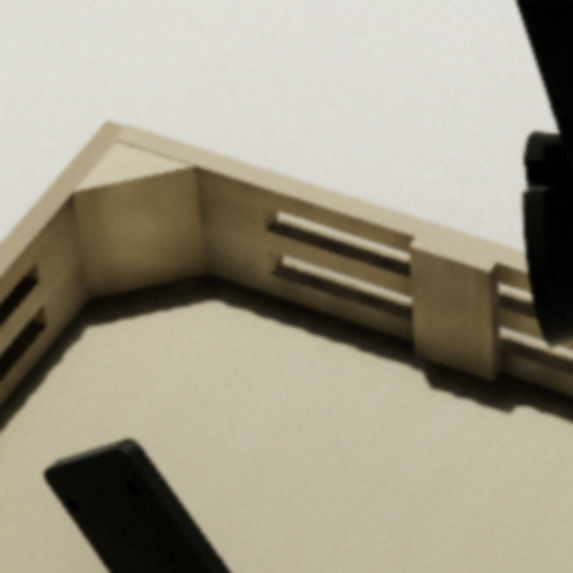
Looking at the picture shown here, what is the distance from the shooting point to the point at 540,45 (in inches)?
35.31

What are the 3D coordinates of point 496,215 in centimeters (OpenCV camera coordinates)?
(7.3, -2.5, 115.9)

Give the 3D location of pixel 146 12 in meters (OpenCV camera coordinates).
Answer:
(-0.053, -0.104, 1.254)

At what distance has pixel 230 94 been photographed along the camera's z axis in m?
1.216

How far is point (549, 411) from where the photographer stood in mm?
1084

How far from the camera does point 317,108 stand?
47.53 inches

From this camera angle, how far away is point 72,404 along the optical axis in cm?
110.1

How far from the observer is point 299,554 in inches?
41.20

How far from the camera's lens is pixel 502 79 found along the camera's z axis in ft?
3.978

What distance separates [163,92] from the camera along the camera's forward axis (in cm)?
121.9

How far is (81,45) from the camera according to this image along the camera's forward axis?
4.075 feet
